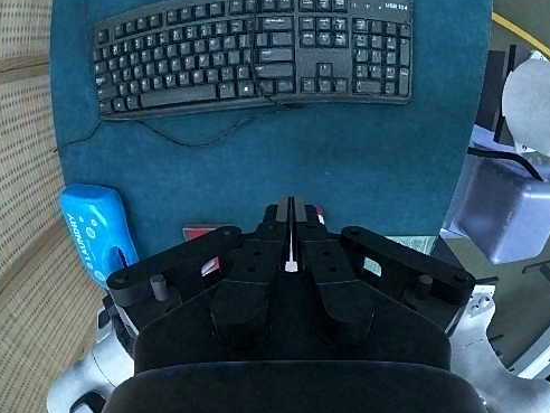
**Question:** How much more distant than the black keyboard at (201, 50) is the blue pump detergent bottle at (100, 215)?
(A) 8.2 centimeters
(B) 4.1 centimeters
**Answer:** A

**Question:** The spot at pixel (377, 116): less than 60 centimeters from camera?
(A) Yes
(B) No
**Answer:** A

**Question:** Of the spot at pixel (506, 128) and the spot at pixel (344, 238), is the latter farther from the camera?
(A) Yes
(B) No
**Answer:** B

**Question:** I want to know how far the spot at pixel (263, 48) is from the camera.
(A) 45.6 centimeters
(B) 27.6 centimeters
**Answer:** B

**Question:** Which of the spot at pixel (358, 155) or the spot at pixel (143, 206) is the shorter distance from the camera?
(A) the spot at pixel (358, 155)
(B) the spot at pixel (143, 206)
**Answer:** A

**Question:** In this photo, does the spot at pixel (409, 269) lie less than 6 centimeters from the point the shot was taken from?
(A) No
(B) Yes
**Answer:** A

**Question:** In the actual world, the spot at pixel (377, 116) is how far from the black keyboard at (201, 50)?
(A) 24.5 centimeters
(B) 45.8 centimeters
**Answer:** A

